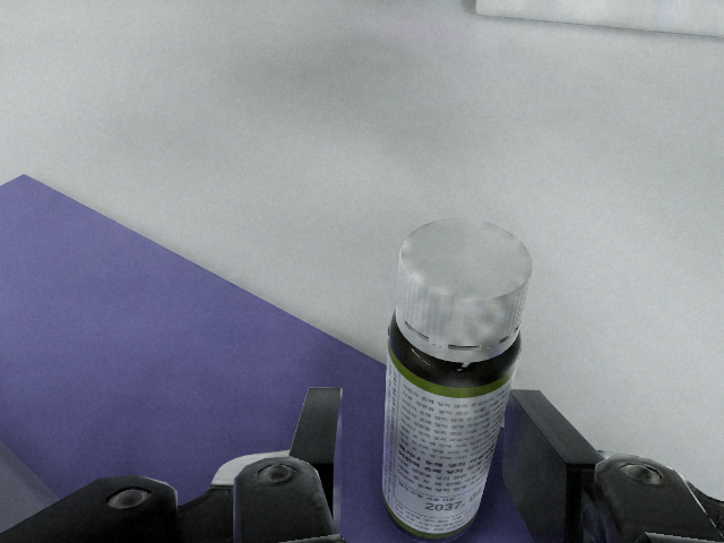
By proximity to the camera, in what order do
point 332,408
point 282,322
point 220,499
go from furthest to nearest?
point 282,322
point 332,408
point 220,499

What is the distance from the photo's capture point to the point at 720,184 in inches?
10.06

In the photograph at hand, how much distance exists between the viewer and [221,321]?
0.186 m

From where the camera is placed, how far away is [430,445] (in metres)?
0.103

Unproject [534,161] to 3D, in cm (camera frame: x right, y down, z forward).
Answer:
(8.5, -5.4, 27.3)

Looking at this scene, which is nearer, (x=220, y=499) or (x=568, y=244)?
(x=220, y=499)

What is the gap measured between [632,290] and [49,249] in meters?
0.221

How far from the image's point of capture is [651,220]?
0.770 feet

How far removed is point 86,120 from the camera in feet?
1.016

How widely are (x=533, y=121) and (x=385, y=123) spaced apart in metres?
0.082

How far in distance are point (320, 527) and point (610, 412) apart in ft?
0.409

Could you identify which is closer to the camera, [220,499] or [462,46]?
[220,499]

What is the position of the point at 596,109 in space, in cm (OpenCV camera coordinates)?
(13.4, -9.3, 31.8)

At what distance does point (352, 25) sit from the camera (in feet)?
1.435

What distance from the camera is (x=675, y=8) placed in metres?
0.406

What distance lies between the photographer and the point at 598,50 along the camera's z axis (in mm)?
392

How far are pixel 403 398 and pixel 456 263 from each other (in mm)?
29
